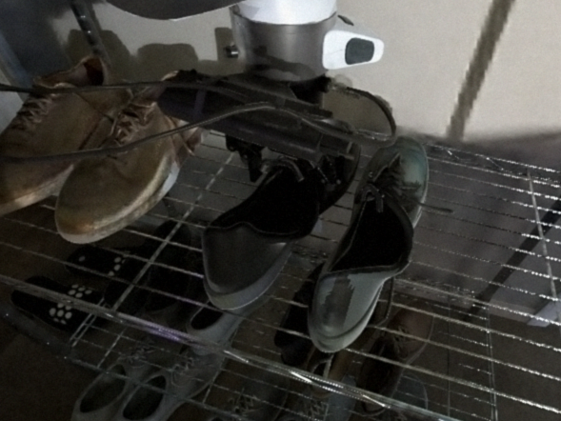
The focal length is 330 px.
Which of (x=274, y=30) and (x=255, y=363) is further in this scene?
(x=255, y=363)

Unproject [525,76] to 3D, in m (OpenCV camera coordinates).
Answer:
(0.381, -0.208, 0.428)

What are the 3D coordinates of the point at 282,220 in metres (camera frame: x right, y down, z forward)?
(0.010, 0.008, 0.413)

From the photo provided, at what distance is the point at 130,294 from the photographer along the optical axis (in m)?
0.802

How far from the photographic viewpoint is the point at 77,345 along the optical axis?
39.50 inches

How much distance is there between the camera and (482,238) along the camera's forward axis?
71.4cm

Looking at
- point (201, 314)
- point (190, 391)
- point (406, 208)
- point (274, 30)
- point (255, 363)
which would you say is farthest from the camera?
point (190, 391)

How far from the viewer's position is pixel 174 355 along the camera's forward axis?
0.937m

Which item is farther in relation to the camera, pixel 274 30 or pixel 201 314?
pixel 201 314

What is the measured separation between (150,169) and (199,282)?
432 mm

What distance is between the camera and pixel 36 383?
957 millimetres

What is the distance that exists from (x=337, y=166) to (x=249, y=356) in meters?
0.209

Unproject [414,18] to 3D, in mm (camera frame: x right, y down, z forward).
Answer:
(203, -289, 434)

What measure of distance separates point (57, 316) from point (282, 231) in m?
0.859

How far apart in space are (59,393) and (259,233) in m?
0.859

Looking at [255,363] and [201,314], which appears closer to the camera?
[255,363]

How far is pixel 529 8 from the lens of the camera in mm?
365

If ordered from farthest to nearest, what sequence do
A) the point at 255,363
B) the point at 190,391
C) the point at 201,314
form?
the point at 190,391 > the point at 201,314 > the point at 255,363

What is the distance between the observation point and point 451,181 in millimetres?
627

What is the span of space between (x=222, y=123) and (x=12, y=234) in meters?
1.290

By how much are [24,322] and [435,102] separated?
82.3 cm

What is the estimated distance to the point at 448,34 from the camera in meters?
0.431

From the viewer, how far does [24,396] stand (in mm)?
942
